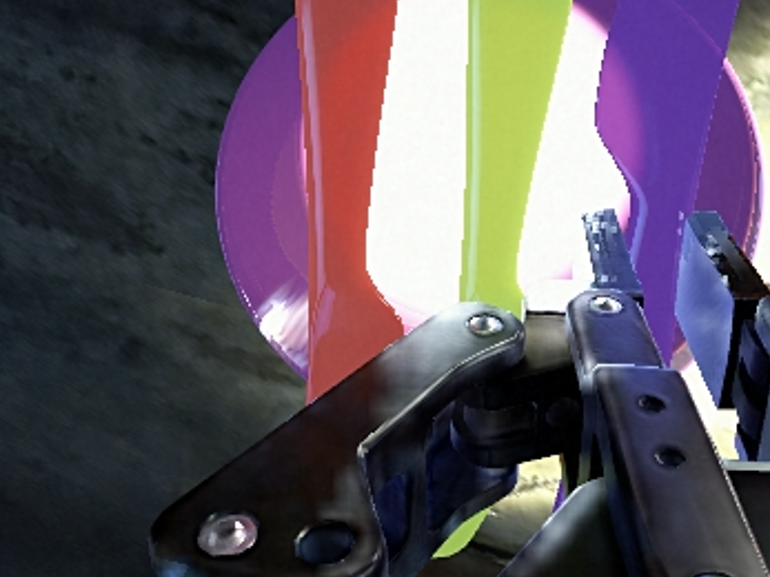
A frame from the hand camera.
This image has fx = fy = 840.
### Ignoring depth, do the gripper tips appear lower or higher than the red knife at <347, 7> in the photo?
lower

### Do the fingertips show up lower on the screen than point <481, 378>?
no

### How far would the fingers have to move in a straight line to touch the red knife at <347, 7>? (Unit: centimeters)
approximately 8 cm

